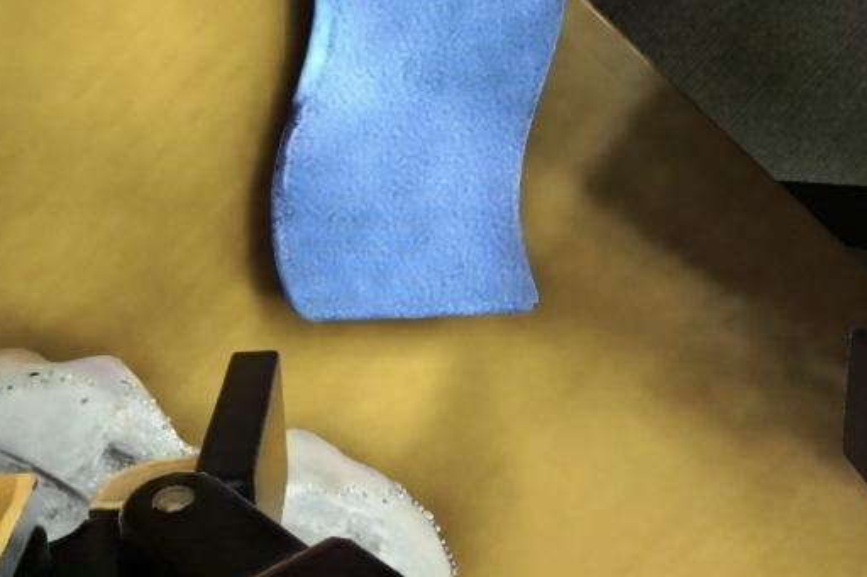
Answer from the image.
move to the blue sponge at pixel column 393, row 32 in tool frame - left: 1.0 inches; up: 1.6 inches; forward: 3.8 inches
the point at column 447, row 276 side-to-side offset from the fingertips - left: 0.5 inches
the point at column 100, row 315 forward distance from tips along the approach axis - 3.9 inches
distance, fingertips to the point at column 434, row 281 - 3.3 inches
TCP advance needed to reach the point at column 447, row 276 - 3.2 inches
the point at column 100, row 315 sideways correction - left: 4.0 inches
